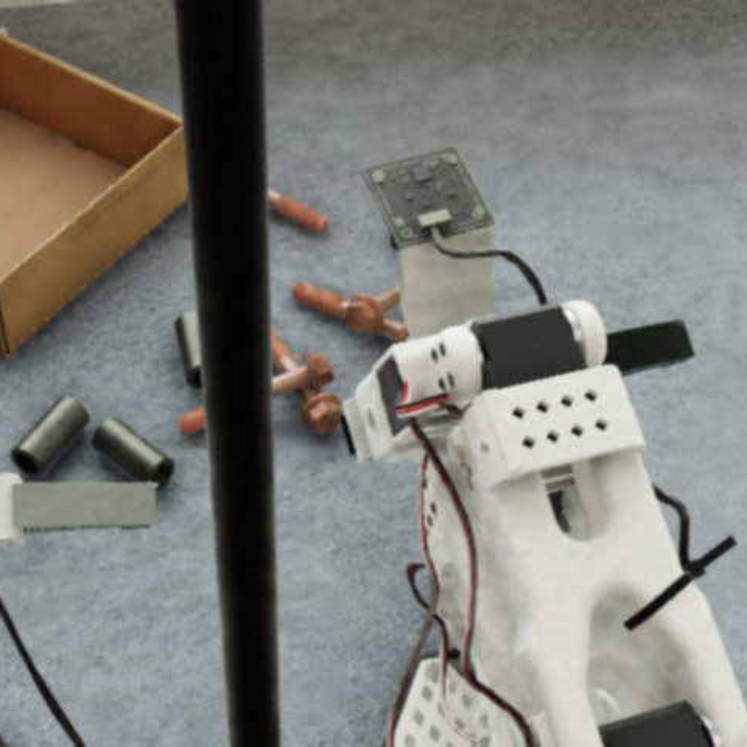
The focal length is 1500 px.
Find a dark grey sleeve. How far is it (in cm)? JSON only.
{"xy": [39, 447], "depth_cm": 65.8}
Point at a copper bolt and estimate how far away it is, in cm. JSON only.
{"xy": [296, 378], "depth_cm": 68.8}
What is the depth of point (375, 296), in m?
0.756
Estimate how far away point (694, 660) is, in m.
0.453
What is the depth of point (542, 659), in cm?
44.5
